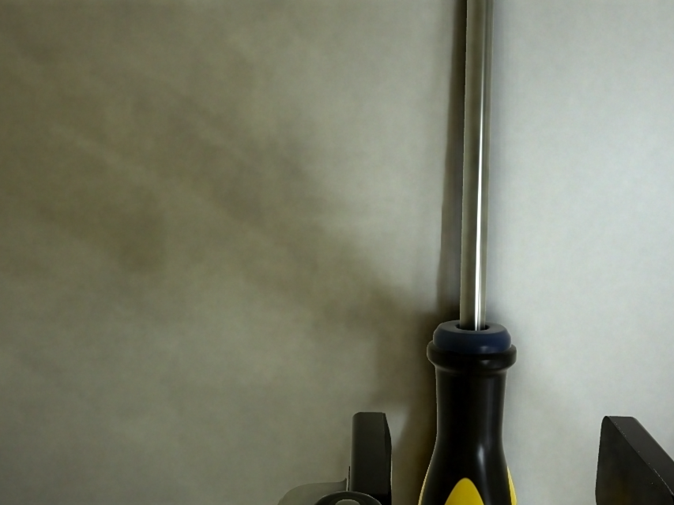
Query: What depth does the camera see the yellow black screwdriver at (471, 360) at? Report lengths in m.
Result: 0.188m
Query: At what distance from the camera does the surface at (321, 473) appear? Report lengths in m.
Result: 0.219m
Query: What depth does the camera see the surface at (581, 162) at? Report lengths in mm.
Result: 199mm
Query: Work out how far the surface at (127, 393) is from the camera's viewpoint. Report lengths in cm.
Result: 21.6cm
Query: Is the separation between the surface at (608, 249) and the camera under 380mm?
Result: yes
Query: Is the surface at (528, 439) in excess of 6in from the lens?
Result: yes
